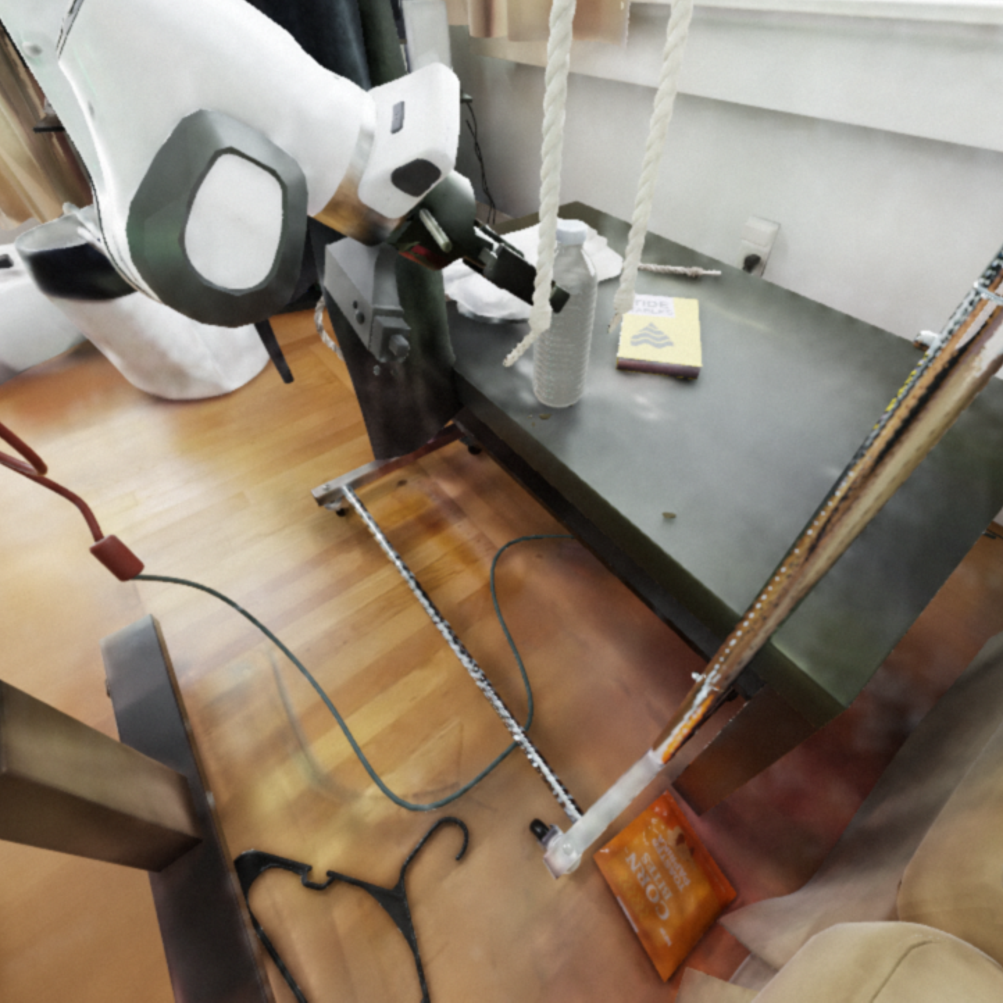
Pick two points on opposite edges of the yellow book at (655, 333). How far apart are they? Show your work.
Actual size ≈ 10.6 cm
Edges: (621, 330), (700, 339)
Apparent size = sqrt((700 - 621)^2 + (339 - 330)^2) = 80 px
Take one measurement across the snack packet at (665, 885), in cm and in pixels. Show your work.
Actual size ≈ 13.2 cm
Edges: (625, 912), (711, 855)
Apparent size = sqrt((711 - 625)^2 + (912 - 855)^2) = 103 px
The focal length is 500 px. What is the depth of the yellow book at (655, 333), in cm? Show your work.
Depth = focal length * actual size / apparent size = 500 * 10.6 / 80 = 66.2 cm
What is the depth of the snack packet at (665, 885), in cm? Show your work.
Depth = focal length * actual size / apparent size = 500 * 13.2 / 103 = 64.1 cm
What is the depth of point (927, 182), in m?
0.902
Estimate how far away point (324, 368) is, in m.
1.427
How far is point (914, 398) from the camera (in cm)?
21.9
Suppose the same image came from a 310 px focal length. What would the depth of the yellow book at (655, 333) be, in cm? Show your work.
Depth = focal length * actual size / apparent size = 310 * 10.6 / 80 = 41.1 cm
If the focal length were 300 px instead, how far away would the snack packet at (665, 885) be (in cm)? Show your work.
Depth = focal length * actual size / apparent size = 300 * 13.2 / 103 = 38.4 cm
